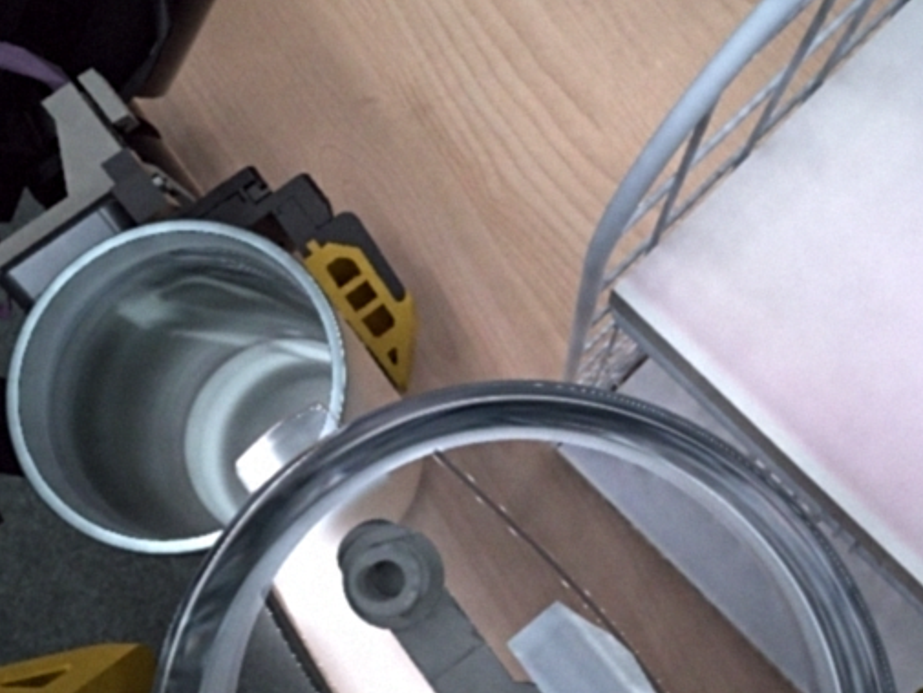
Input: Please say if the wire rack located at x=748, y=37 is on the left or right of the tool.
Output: right
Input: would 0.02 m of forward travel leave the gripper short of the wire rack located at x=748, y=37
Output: Yes.
